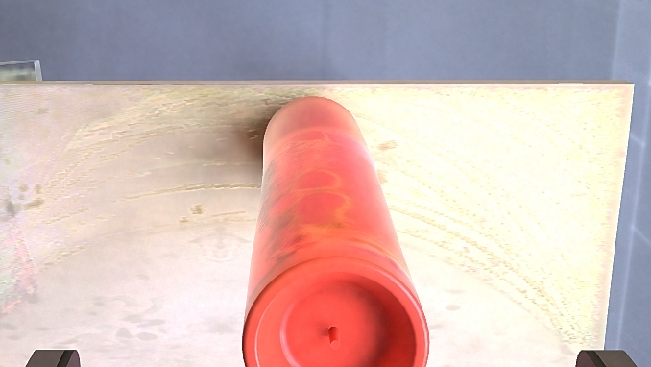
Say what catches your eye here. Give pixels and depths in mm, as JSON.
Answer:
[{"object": "red candle", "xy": [301, 314], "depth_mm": 214}]

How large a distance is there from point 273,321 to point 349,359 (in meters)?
0.019

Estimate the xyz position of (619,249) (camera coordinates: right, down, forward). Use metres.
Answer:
(0.266, 0.060, 0.947)

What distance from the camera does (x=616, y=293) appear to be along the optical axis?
0.958 m

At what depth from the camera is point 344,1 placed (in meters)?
0.879

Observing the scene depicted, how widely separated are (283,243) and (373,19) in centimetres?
68.0

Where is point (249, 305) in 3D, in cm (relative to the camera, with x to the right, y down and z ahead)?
(-1.6, 2.5, 20.9)

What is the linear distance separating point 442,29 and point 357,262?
2.318 ft

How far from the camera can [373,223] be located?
0.238 meters

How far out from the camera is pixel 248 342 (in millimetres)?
206

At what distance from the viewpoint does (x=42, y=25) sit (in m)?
0.875

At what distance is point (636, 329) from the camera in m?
0.968

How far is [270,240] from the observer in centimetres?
23.4

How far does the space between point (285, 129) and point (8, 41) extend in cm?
59.2

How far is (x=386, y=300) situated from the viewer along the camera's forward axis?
0.210 m
